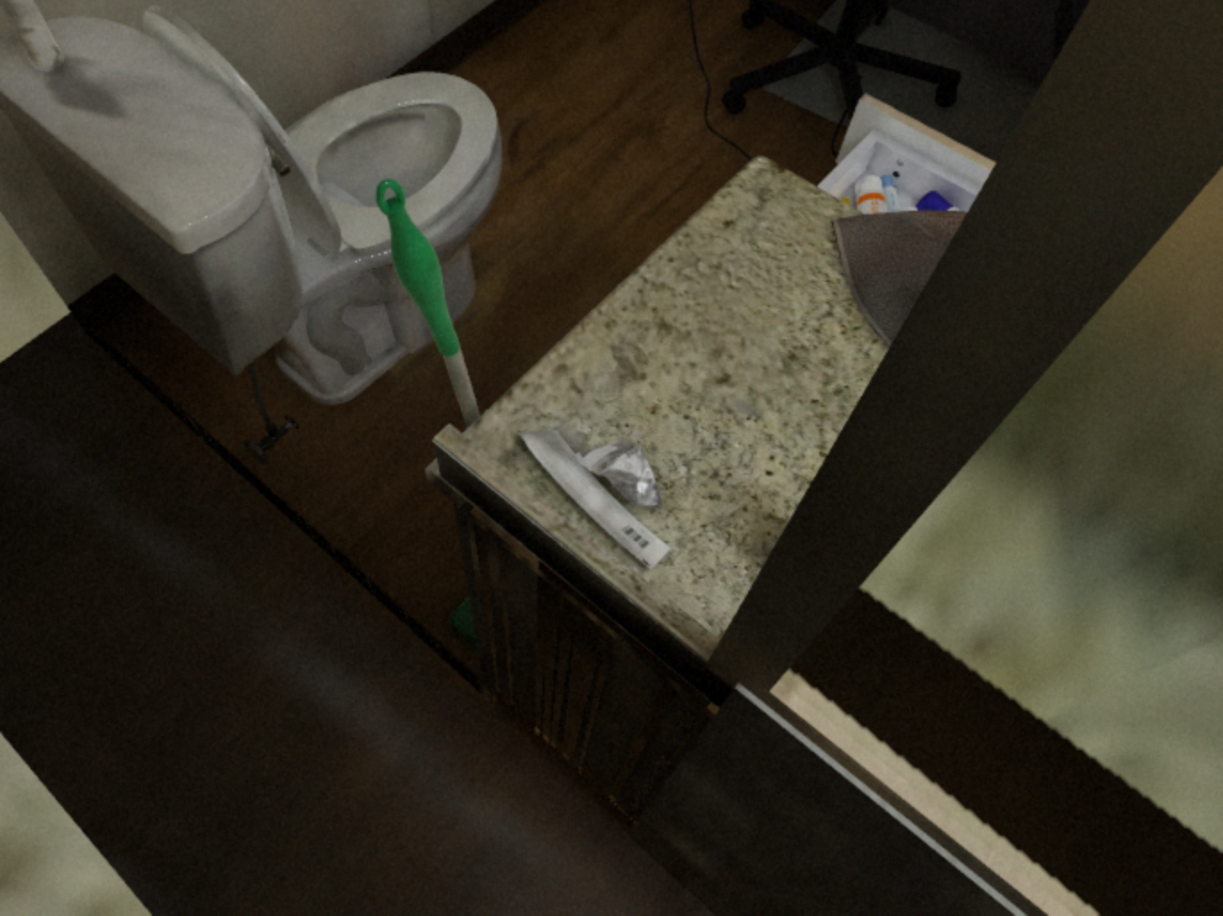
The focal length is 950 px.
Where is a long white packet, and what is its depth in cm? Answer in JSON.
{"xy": [634, 531], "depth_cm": 88.6}
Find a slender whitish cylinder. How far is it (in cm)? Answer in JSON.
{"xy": [38, 33], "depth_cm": 122.1}
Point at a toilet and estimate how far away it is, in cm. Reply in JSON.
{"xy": [152, 102], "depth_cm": 123.6}
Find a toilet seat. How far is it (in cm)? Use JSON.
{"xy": [324, 122], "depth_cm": 174.4}
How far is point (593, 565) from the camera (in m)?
0.79
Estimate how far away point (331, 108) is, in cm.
176.0
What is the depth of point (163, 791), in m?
1.55
